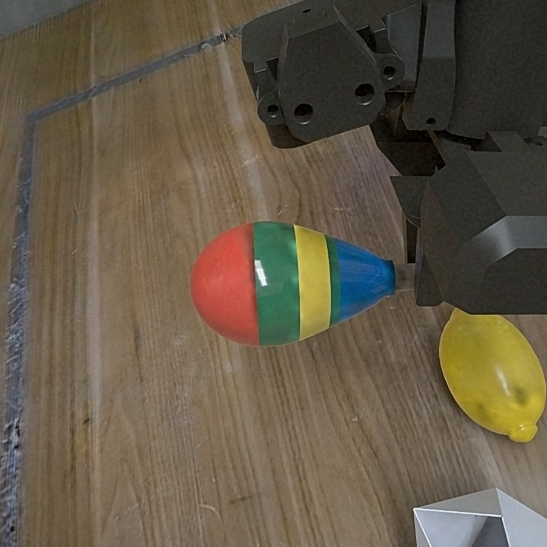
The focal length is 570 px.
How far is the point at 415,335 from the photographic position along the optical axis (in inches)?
16.90

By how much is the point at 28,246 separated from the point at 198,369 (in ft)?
0.88

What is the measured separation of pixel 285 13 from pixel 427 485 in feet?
0.98

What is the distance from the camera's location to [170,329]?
500 millimetres

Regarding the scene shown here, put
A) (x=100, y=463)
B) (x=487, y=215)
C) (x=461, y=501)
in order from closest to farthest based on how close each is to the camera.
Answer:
(x=487, y=215) < (x=461, y=501) < (x=100, y=463)

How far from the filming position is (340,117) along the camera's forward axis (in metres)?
0.17

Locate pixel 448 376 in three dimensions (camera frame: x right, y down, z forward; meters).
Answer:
(0.112, 0.066, 0.366)

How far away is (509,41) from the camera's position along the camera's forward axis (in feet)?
0.56

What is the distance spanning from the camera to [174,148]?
628mm

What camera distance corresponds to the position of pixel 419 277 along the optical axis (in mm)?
244

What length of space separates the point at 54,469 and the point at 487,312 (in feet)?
1.36

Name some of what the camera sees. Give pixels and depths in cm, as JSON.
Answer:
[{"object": "multicoloured maraca", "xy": [301, 297], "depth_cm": 23.8}, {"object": "yellow lemon", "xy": [500, 400], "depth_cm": 33.7}]

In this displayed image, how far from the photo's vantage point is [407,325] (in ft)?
1.43

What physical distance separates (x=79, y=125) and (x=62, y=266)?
212 millimetres

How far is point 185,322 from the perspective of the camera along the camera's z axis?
1.639 feet

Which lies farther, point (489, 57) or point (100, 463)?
point (100, 463)

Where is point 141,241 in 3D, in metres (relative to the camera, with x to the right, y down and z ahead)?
(-0.130, -0.032, 0.568)

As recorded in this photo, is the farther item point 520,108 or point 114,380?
point 114,380
